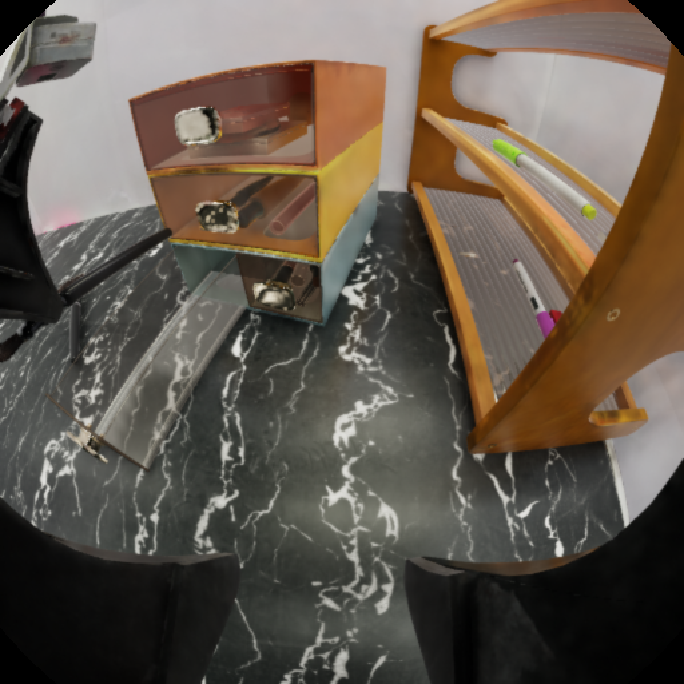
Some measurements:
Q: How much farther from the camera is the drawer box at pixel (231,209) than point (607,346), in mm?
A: 93 millimetres
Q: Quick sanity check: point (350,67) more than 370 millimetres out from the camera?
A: No
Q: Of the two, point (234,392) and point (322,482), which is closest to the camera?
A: Point (322,482)
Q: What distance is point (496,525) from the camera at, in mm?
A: 173 millimetres
